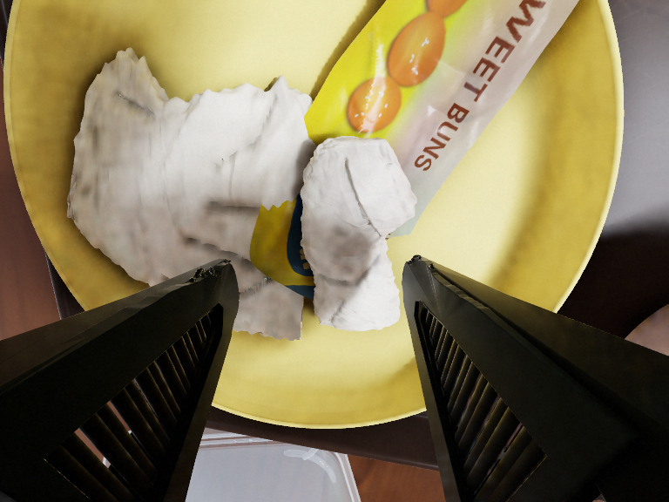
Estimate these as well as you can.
1. Tell me how much farther the gripper must advance to line up with the small crumpled white tissue located at [338, 212]. Use a full sentence.
In the gripper's forward direction, the gap from the tips to the small crumpled white tissue located at [338, 212] measures 2.0 cm.
2. How far away is the point at [0, 250] from the hand's fingertips? Use a full sentence.
The gap from the gripper tips to the point at [0, 250] is around 17.2 cm.
3. Work out how far left or right the point at [336, 333] is from the claw. Use a full sentence.
To be in line with the point at [336, 333], the fingertips should slide 0.3 cm right.
4. Give the along-axis distance from the fingertip plane to the point at [336, 333]. Use a full sentence.
Only counting the approach direction, the point at [336, 333] is forward of the fingertip plane by 2.3 cm.
5. In this picture, the point at [598, 214] is left of the gripper or right? Use a full sentence.
Aligning the TCP with the point at [598, 214] requires a shift to the right.
6. Tell me the along-axis distance from the gripper's tips to the point at [598, 214]. Use a full sentence.
Looking down the gripper's axis, the fingertips are behind the point at [598, 214] by 1.0 cm.
